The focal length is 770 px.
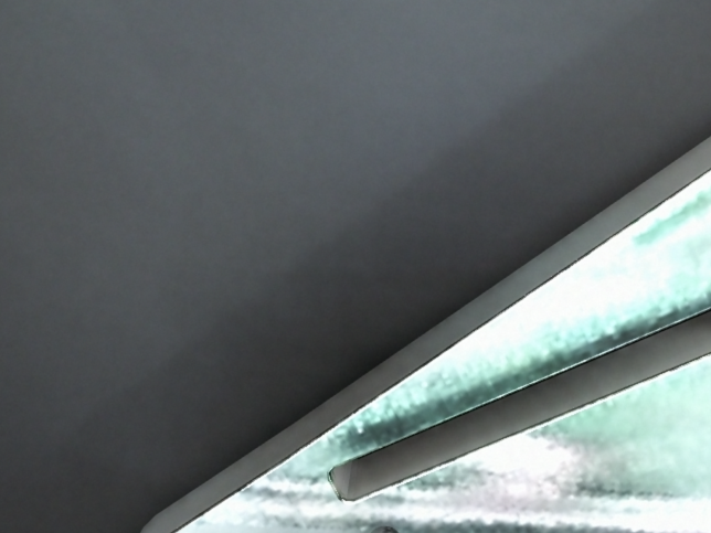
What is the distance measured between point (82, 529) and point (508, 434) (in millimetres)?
118

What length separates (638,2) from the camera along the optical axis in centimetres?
16.4

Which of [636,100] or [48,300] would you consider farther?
[48,300]

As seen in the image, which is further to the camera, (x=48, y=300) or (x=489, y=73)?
(x=48, y=300)

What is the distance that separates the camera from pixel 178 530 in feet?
0.588

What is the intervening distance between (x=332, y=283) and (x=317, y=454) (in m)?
0.040

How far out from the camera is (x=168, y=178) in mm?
181

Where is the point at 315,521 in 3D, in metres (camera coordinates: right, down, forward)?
(-0.009, 0.059, 0.176)

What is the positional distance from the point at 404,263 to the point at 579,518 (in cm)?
7.0

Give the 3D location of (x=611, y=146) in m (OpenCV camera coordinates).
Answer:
(0.057, -0.027, 0.172)

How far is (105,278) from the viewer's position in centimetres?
18.8

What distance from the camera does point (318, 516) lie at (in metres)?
0.176

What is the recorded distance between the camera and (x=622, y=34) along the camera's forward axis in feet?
0.545

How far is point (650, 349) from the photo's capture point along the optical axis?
174mm

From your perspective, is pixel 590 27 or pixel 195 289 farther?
pixel 195 289

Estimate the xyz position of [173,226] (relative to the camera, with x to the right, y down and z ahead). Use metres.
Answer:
(-0.043, -0.009, 0.183)

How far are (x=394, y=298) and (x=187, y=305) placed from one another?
0.166 ft

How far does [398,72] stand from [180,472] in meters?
0.114

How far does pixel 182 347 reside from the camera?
0.625 ft

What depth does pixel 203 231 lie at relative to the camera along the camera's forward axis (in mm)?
183
